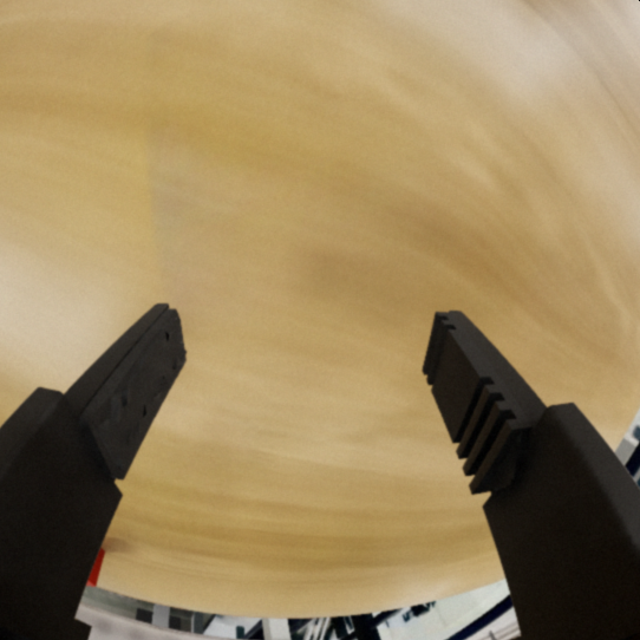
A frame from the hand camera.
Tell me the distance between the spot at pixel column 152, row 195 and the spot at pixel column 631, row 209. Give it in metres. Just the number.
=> 0.296
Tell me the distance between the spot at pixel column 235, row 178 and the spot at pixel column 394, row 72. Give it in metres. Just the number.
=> 0.076
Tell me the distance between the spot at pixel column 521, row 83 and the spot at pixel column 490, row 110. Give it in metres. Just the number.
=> 0.033
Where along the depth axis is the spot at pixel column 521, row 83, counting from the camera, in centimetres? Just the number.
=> 10.5
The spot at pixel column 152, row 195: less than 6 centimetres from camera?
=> Nope.
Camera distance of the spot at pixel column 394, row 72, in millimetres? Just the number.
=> 96
